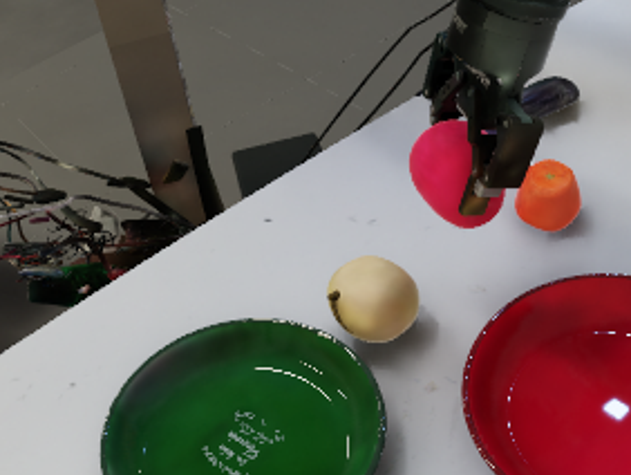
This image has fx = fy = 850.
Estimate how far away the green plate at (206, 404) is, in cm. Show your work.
Physical span ~ 22.6 cm
Edge pixels: (101, 439), (384, 439)
Span in pixels = 384 - 101 = 283 px
Distance = focal length * physical span / span in pixels = 850 * 22.6 / 283 = 67.9 cm
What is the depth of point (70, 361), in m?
0.74
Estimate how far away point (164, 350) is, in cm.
70.3
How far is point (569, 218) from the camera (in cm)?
78.9
